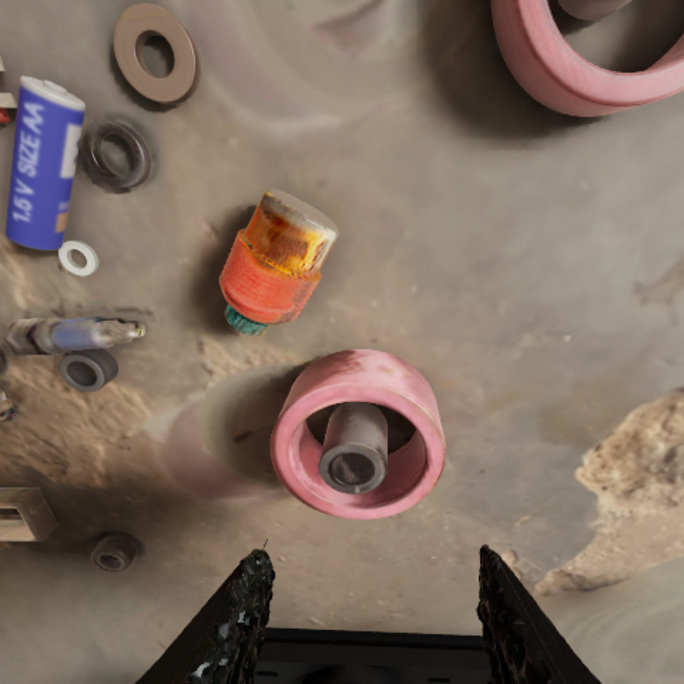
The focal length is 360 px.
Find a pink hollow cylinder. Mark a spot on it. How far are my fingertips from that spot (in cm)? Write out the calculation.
Where the fingertips would meet: at (373, 563), depth ≈ 9.8 cm
Pink hollow cylinder: at (413, 458), depth ≈ 16.1 cm
Ahead = object depth - fingertip depth = 16.1 - 9.8 = 6.3 cm
Right of the fingertips ≈ 1.6 cm
Down from the fingertips ≈ -0.9 cm
Total distance = √(ahead² + right² + down²) = √(6.3² + 1.6² + (-0.9)²) = 6.6 cm
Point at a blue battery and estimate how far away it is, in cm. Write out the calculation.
Position in the image: (37, 198)
Opposite edges: (37, 249), (53, 82)
Apparent span = √((53 - 37)² + (249 - 82)²) = 168 px
Physical span ≈ 5.3 cm
Distance = focal length × physical span / apparent span = 360 × 5.3 / 168 = 11.4 cm
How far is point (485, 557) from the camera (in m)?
0.090
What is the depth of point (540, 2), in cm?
9.1
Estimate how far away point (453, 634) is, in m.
0.245
